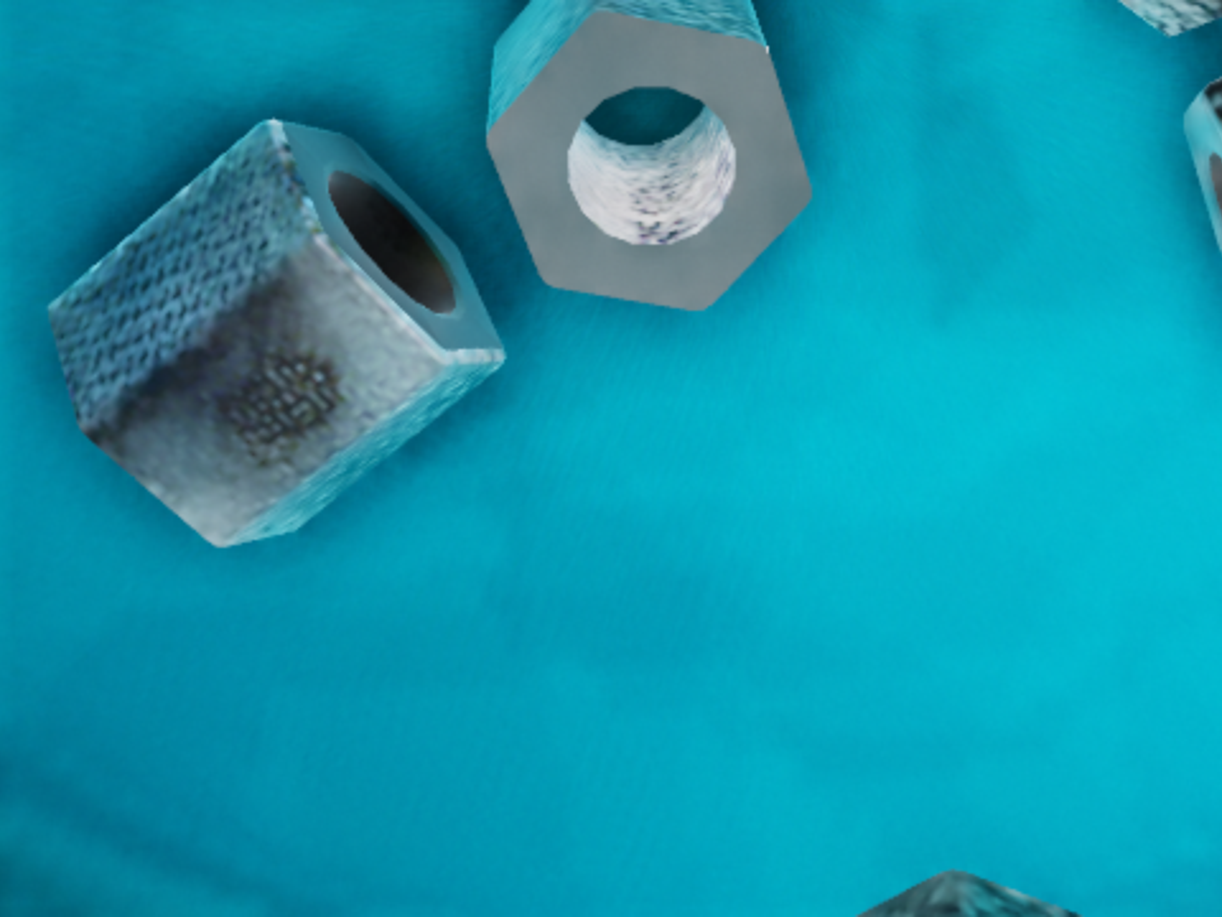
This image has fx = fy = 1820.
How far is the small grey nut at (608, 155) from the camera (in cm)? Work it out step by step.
Physical size ~ 1.8 cm
Edges: (491, 155), (801, 155)
Apparent size = 801 - 491 = 310 px
Distance = focal length * physical size / apparent size = 1820 * 1.8 / 310 = 10.6 cm
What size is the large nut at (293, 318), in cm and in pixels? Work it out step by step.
Physical size ~ 2.7 cm
Edges: (122, 466), (421, 209)
Apparent size = sqrt((421 - 122)**2 + (466 - 209)**2) = 394 px
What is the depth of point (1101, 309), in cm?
13.8
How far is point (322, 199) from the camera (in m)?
0.112
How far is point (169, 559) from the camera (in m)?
0.138
